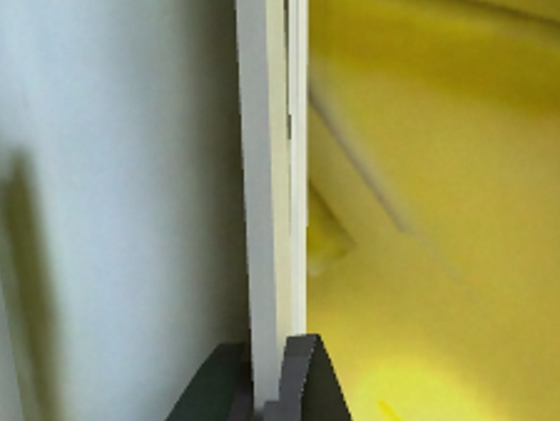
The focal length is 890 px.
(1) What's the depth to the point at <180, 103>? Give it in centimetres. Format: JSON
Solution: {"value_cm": 9.7}
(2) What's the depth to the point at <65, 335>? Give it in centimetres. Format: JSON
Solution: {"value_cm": 10.7}
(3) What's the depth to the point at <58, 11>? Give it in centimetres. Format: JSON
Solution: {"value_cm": 9.4}
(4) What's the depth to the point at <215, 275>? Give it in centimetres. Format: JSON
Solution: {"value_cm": 10.3}
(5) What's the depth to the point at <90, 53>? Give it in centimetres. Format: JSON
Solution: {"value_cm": 9.6}
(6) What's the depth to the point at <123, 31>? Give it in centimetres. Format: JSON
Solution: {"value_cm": 9.5}
